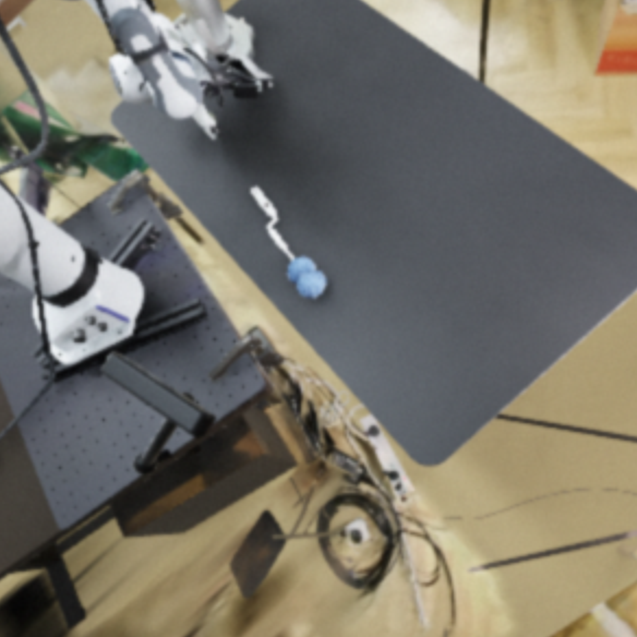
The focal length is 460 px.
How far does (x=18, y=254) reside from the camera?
0.713m

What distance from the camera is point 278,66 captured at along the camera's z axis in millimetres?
1305

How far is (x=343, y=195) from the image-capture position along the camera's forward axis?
109.7 cm

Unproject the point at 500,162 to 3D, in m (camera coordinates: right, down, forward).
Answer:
(0.395, -0.323, 1.025)

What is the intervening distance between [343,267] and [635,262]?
22.45 inches

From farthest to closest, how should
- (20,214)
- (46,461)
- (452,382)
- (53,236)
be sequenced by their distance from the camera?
1. (46,461)
2. (452,382)
3. (53,236)
4. (20,214)

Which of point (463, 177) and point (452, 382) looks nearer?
point (452, 382)

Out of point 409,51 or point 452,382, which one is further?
point 409,51

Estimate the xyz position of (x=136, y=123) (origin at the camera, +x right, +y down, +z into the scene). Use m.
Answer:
(-0.475, -0.500, 1.362)

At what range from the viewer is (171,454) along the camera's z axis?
84.8 cm

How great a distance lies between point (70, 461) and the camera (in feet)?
2.953

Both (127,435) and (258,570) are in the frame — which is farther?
(258,570)

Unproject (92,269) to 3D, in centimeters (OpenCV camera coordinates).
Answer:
(-38.5, -7.5, 84.5)

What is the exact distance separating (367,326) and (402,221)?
0.817ft

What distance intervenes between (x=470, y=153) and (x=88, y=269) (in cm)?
80.5

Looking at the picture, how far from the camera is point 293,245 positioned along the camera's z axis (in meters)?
1.080

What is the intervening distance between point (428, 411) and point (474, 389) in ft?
0.315

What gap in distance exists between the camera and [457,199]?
1017 mm

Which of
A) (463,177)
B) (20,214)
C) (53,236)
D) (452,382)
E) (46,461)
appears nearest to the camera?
(20,214)

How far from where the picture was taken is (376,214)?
105.4 centimetres

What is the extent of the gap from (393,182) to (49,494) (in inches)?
37.99

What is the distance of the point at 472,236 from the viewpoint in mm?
973

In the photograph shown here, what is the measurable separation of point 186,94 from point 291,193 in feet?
0.910
